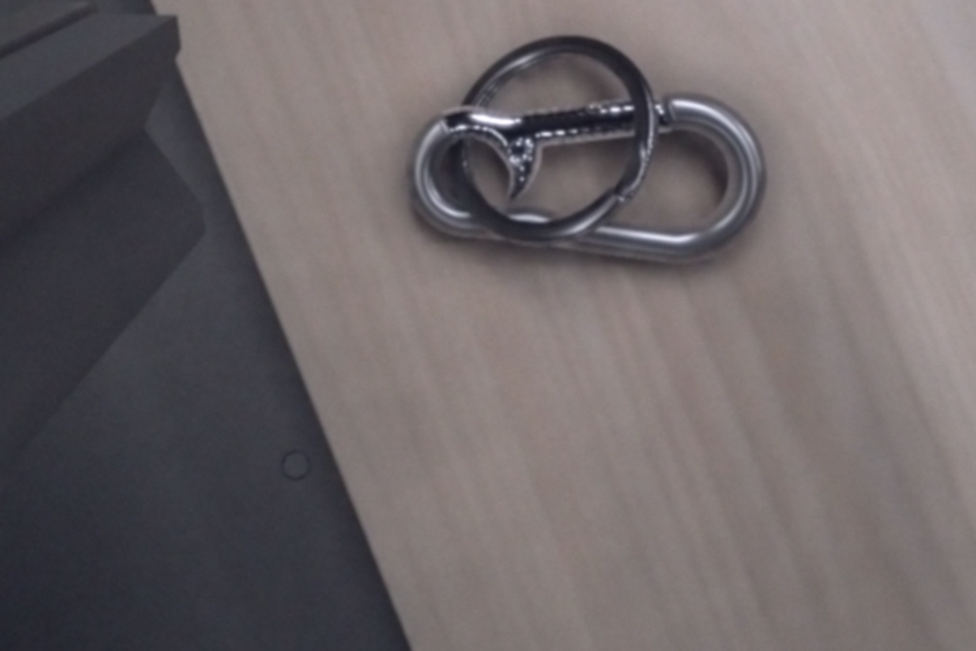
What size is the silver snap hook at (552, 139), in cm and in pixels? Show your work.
True size ≈ 4.6 cm
Edge pixels: (424, 124), (766, 165)
Apparent size = √((766 - 424)² + (165 - 124)²) = 344 px
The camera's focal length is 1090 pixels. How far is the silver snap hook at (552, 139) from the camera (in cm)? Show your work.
Depth = focal length · true size / apparent size = 1090 · 4.6 / 344 = 14.6 cm
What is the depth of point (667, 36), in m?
0.156
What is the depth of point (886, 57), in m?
0.154
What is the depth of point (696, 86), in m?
0.155
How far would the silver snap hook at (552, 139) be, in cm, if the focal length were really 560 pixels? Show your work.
Depth = focal length · true size / apparent size = 560 · 4.6 / 344 = 7.5 cm
